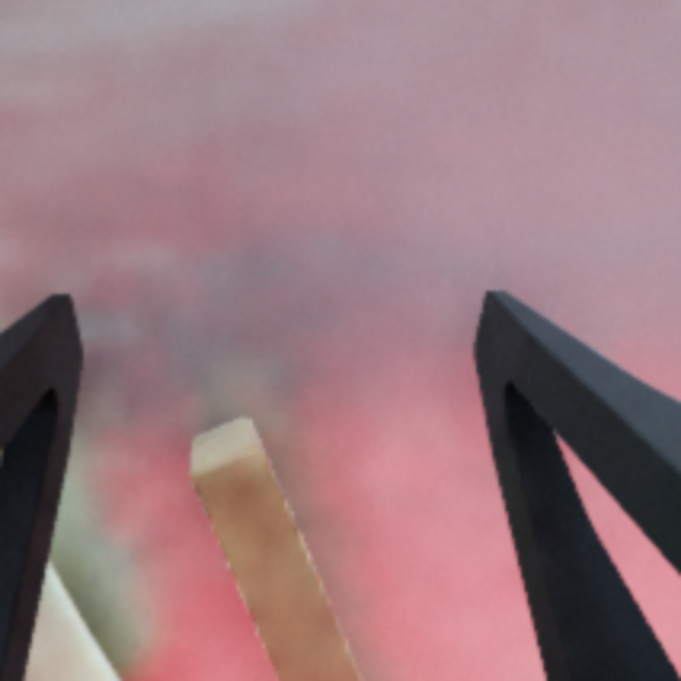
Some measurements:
Looking through the camera, the spot at (193, 340) is about 14.1 centimeters away.
In this image, the depth of the spot at (609, 391) is roughly 8.3 centimeters.
The brown rectangular block at pixel (305, 663) has a depth from the camera of 13.6 centimeters.
Of the spot at (330, 17) and the spot at (436, 356), the more remote from the camera is the spot at (436, 356).
The estimated distance from the spot at (436, 356) to the brown rectangular block at pixel (305, 663) is 6.1 centimeters.
